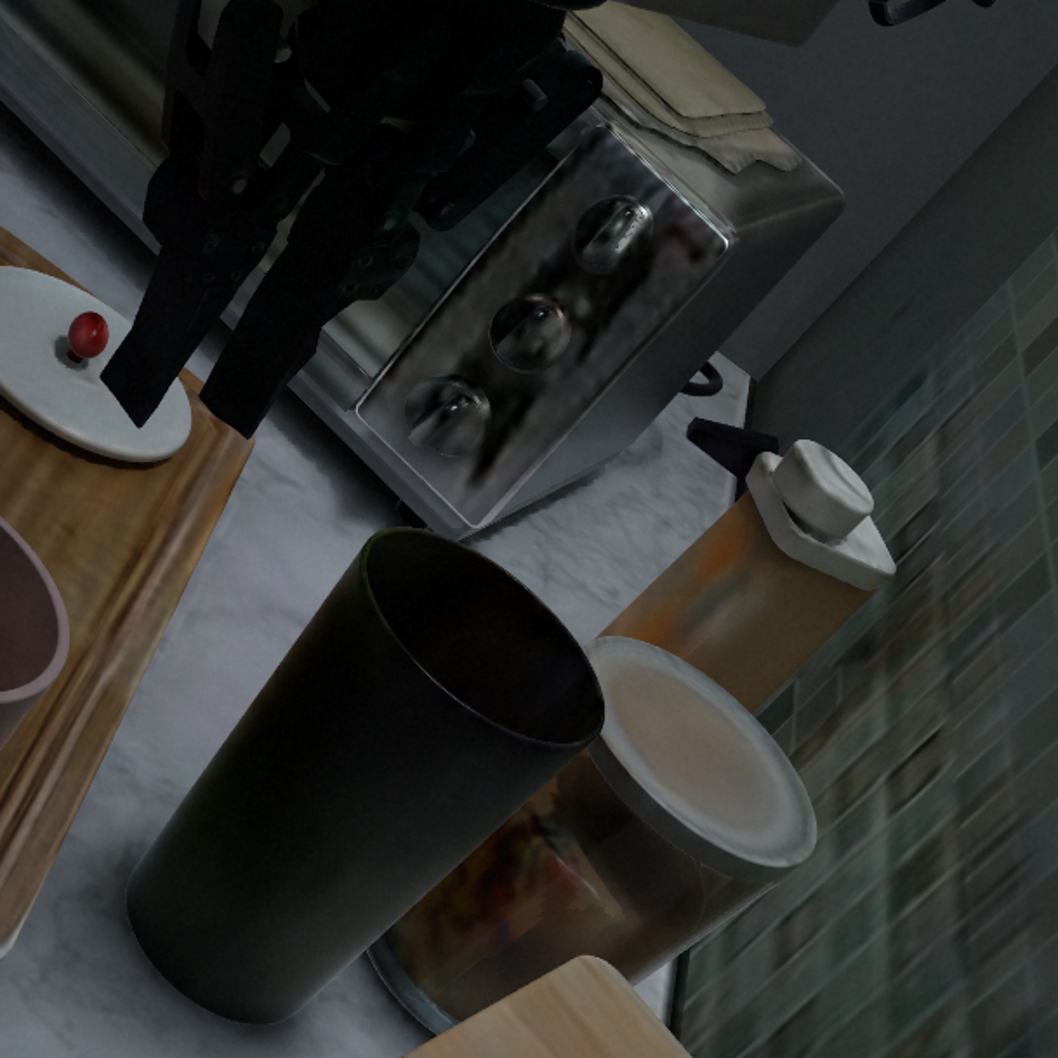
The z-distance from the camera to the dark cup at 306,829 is 71.4 centimeters.
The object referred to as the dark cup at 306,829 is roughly 17.5 centimeters long.
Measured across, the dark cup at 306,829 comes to 8.3 centimeters.
